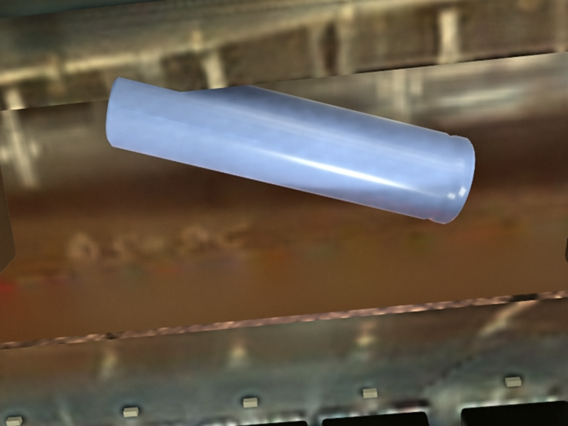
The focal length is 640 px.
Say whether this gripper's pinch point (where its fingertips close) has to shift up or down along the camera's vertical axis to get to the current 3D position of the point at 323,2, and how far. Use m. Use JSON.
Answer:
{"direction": "up", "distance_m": 0.035}

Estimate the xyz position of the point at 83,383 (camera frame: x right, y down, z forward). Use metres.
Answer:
(-0.033, 0.028, 0.106)

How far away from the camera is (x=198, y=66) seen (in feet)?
0.369

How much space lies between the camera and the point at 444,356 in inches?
4.03

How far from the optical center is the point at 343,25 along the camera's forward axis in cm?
10.9

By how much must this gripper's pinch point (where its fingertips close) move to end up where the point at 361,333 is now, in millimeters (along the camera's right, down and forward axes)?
(12, 20, 17)

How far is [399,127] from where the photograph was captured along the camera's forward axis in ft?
0.393

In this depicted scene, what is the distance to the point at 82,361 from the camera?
0.104 metres

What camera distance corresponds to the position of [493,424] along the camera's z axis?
0.332 feet

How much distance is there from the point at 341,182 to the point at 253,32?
0.101ft

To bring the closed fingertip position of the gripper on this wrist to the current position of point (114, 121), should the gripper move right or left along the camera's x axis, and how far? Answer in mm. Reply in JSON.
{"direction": "left", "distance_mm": 31}

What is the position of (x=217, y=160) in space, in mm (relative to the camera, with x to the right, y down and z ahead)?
(-12, -10, 118)

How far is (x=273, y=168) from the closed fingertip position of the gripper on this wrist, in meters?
0.035

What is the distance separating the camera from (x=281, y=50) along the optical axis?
111 mm

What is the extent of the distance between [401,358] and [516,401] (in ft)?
0.070

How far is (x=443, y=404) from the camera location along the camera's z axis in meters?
0.106

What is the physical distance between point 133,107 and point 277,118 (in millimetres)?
26

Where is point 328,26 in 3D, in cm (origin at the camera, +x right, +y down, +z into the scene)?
(0.8, -3.2, 10.9)

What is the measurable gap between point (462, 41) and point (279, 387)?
0.217ft

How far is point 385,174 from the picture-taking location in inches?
4.60

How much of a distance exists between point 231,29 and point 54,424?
7.4cm
